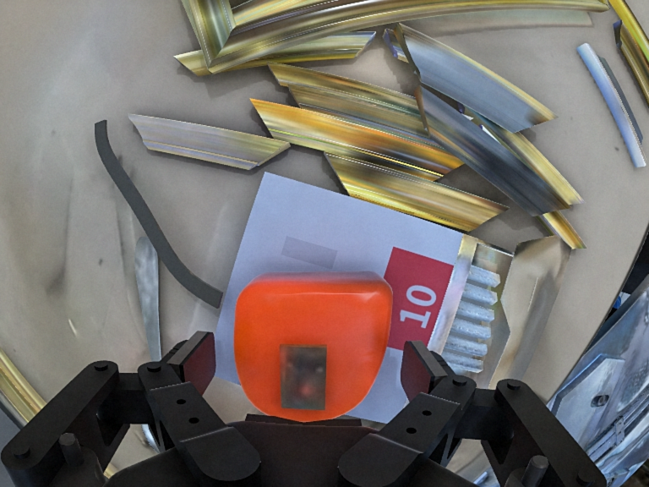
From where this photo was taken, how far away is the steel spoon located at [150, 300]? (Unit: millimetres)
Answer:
Estimated at 198mm.
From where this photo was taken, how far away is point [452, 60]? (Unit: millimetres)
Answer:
Estimated at 164mm.
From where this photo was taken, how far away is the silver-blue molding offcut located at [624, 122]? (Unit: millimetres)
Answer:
Estimated at 183mm.
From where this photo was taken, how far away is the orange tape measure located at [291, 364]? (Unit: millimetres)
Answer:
Estimated at 133mm.
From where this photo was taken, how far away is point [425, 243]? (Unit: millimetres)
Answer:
Estimated at 171mm.
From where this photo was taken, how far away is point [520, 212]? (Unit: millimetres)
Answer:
Estimated at 200mm.
